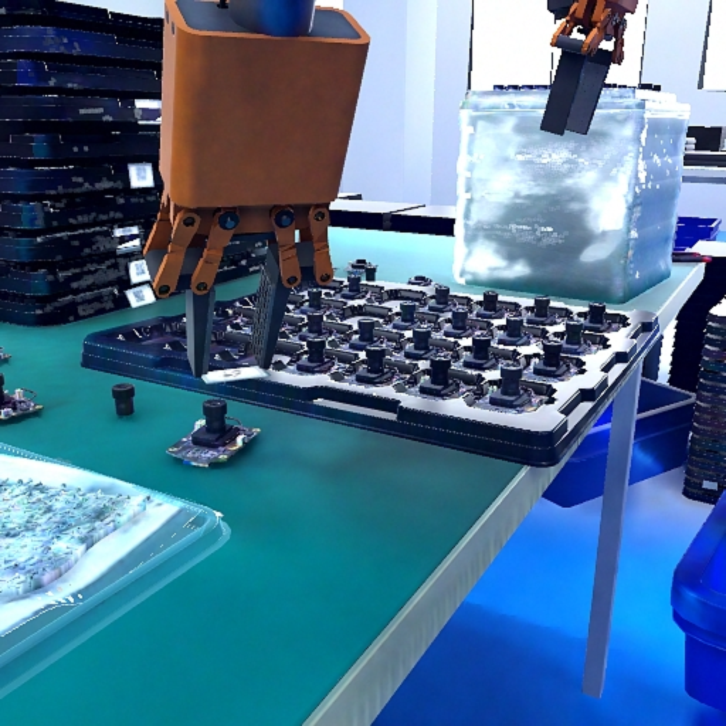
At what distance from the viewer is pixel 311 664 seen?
28.4 centimetres

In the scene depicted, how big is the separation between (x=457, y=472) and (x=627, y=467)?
34.14 inches

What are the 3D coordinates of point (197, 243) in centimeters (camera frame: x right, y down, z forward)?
(-8.8, -6.4, 41.5)

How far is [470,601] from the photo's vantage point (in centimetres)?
161.9

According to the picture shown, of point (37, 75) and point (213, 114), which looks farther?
point (37, 75)

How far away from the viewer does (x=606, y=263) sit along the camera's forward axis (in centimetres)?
84.6

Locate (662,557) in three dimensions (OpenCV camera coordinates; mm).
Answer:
(687, 447, 1790)

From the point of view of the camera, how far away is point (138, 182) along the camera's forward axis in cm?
79.8

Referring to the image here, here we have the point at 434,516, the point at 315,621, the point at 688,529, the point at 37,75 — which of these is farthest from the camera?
the point at 688,529

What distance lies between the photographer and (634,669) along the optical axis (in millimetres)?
1421

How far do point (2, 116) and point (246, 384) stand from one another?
1.223 feet

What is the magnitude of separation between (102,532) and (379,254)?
0.854 meters

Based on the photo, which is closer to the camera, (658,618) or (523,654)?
(523,654)

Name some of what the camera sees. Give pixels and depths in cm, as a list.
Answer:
- small black cylinder [122,404]: 51.3 cm
- circuit board [207,448]: 45.7 cm
- translucent container [525,99]: 86.3 cm
- small white label [233,373]: 46.0 cm

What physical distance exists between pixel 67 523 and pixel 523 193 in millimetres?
666

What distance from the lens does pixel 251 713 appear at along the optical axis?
0.260 m

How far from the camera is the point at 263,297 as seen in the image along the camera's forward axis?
445 mm

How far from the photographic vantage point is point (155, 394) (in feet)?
1.838
